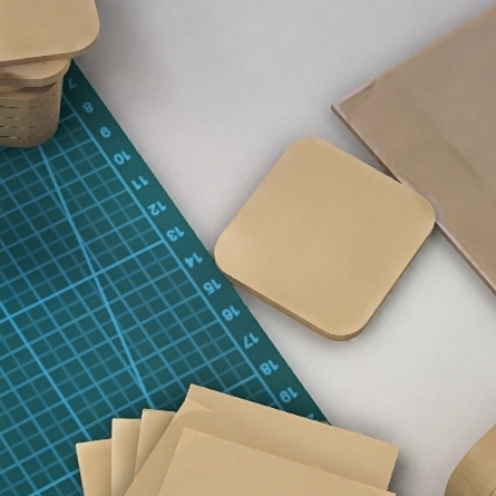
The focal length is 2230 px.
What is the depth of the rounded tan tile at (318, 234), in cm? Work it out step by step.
Real span ≈ 5.0 cm
Edge pixels: (251, 195), (397, 280)
Span in the image = √((397 − 251)² + (280 − 195)²) = 169 px
Distance = focal length × real span / span in the image = 2230 × 5.0 / 169 = 66.0 cm
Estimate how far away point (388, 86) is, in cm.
68.2
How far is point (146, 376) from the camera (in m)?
0.623
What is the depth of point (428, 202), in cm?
66.3
